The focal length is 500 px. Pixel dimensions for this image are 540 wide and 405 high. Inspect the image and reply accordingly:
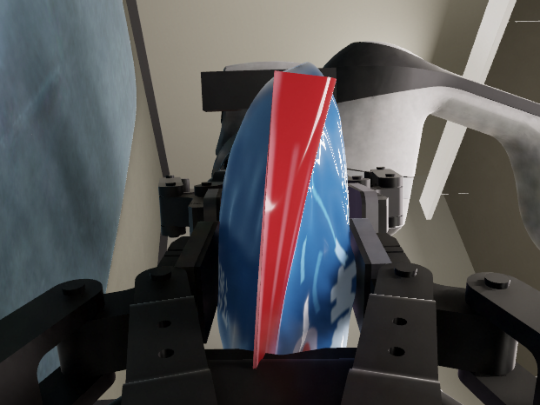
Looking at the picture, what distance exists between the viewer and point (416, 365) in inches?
2.89

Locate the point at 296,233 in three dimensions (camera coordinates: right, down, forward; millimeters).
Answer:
(5, 6, 90)

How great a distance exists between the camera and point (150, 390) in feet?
0.217

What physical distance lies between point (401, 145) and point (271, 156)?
0.363 meters

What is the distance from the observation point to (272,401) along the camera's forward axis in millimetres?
76

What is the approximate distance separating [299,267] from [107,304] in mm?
45

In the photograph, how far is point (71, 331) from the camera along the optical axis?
0.102 metres

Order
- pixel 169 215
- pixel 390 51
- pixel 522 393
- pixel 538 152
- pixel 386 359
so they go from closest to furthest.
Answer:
pixel 386 359
pixel 522 393
pixel 169 215
pixel 390 51
pixel 538 152

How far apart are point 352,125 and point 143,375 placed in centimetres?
36.8

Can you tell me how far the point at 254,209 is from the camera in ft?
0.377

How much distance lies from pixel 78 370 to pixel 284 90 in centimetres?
7.9

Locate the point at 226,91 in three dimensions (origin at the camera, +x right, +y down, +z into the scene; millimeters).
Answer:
(-29, -74, 330)

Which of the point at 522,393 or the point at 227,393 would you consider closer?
the point at 227,393

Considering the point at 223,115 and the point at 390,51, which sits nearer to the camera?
the point at 223,115

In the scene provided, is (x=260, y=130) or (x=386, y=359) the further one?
(x=260, y=130)

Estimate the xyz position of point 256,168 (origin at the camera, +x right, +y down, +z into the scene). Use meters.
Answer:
(-0.003, -0.008, 0.121)

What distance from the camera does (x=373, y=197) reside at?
0.646 feet

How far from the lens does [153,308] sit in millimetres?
92

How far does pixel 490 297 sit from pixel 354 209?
0.365 feet

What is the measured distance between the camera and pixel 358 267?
0.132 metres

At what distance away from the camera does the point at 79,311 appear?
0.341ft

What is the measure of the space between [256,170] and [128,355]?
0.184 feet

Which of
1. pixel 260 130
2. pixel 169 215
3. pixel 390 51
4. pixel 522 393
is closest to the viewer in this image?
pixel 522 393
